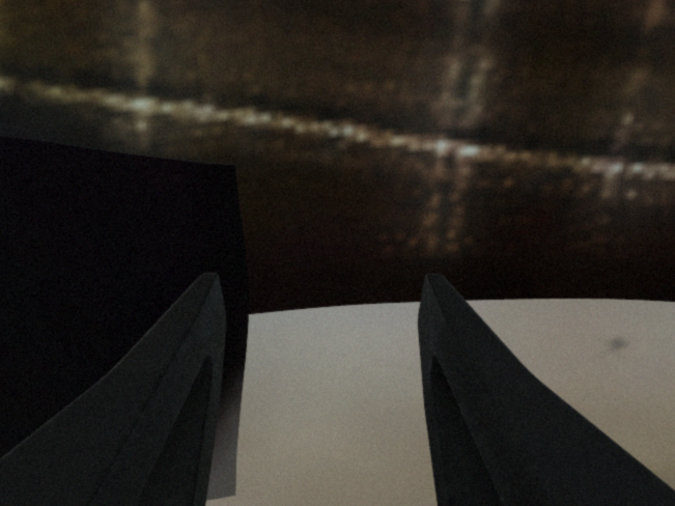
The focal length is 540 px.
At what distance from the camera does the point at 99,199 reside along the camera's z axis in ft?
0.339

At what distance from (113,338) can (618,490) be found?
4.05 inches

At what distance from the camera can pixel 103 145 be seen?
0.385 feet

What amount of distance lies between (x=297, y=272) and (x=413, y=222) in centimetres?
2.9

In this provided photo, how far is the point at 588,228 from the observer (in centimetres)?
12.5

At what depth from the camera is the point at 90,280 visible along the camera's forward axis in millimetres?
113

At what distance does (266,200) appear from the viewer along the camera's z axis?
0.400 ft

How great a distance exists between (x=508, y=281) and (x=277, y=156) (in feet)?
0.200

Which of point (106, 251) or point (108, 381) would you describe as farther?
point (106, 251)

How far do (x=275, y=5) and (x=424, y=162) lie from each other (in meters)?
0.045

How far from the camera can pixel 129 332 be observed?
121 millimetres

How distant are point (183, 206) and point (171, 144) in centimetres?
1.9

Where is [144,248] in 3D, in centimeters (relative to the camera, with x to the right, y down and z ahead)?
(-3.9, -0.1, 11.0)

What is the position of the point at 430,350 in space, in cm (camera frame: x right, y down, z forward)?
(1.7, 1.7, 9.8)

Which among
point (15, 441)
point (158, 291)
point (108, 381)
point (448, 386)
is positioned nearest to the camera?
point (108, 381)

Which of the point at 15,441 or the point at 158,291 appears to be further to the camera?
the point at 15,441

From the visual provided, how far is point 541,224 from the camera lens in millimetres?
124

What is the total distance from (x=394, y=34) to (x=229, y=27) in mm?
34

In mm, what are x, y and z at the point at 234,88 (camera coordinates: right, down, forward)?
(-22, -35, 114)

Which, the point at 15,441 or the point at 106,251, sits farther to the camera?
the point at 15,441

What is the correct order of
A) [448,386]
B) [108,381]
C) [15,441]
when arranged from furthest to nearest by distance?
[15,441]
[448,386]
[108,381]

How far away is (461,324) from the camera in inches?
3.27

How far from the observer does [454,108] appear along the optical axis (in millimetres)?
116
